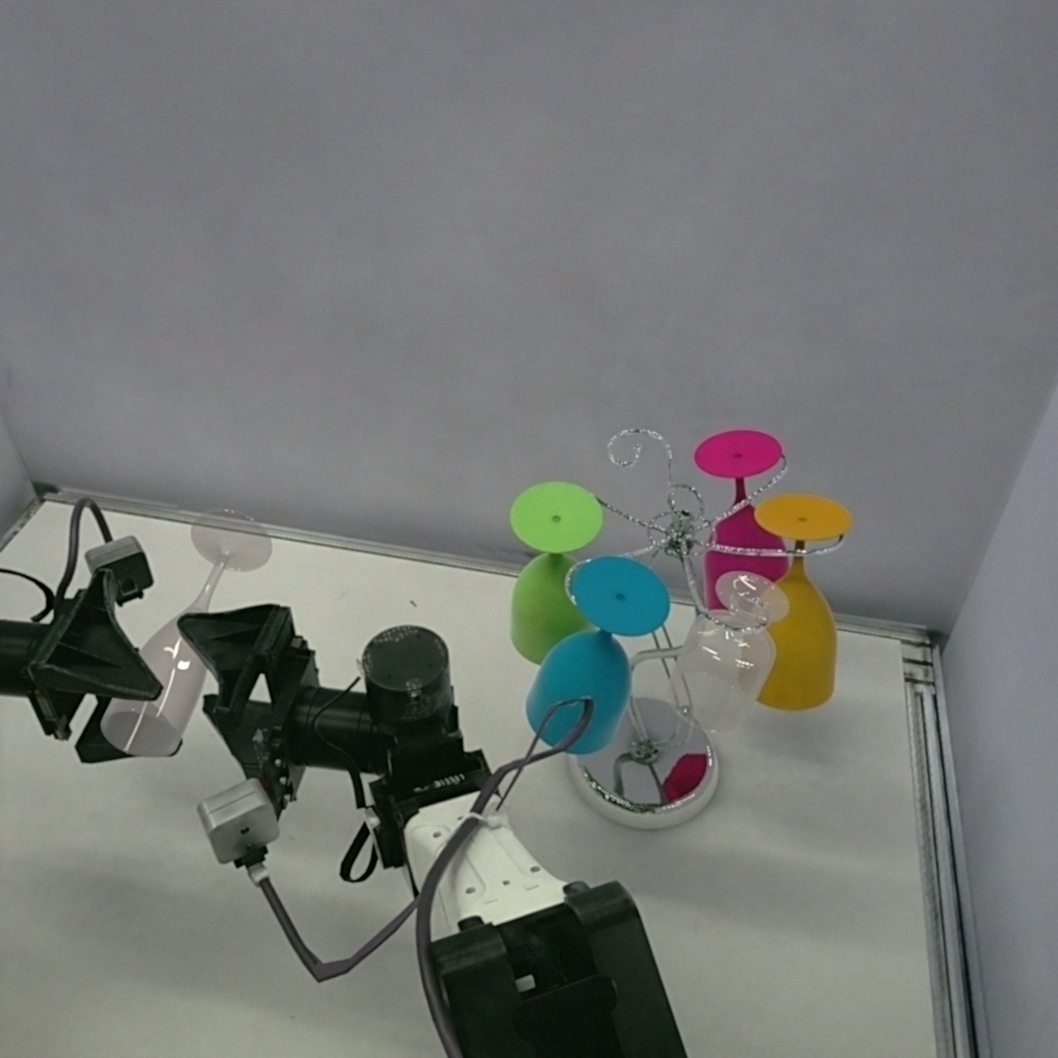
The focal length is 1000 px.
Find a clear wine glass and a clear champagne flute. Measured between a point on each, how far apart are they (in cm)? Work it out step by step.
Clear wine glass: at (726, 660), depth ~ 74.5 cm
Clear champagne flute: at (173, 665), depth ~ 72.4 cm
Difference in the image plane ~ 40.3 cm
Depth difference = 74.5 - 72.4 = 2.1 cm
Total distance = sqrt(difference in the image plane**2 + depth difference**2) = sqrt(40.3**2 + 2.1**2) = 40.4 cm
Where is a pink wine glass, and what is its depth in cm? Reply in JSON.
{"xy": [756, 449], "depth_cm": 87.7}
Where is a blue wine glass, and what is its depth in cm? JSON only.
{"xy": [606, 584], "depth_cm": 75.9}
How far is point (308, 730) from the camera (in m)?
0.692
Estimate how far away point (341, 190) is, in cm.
98.4
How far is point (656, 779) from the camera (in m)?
1.002
